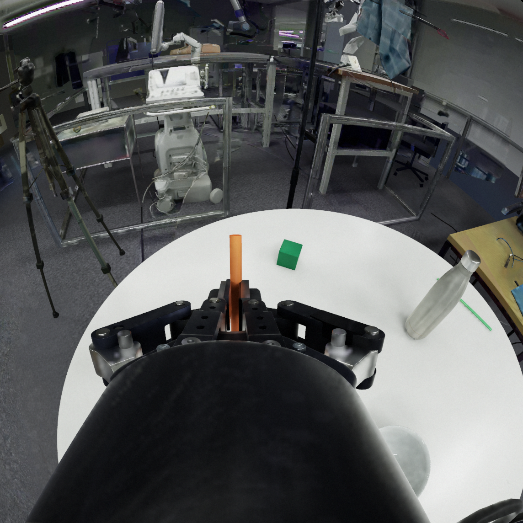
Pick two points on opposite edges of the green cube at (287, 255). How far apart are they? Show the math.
Real span ≈ 6.7 cm
Opposite edges: (285, 267), (292, 241)
Apparent span = √((292 - 285)² + (267 - 241)²) = 27 px
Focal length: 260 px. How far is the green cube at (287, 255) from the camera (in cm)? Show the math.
Depth = focal length · real span / apparent span = 260 · 6.7 / 27 = 64.5 cm
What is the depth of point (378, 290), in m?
0.622
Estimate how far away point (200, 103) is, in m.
1.325
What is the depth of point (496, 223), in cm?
95.2
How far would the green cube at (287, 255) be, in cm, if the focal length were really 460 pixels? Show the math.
Depth = focal length · real span / apparent span = 460 · 6.7 / 27 = 114.1 cm
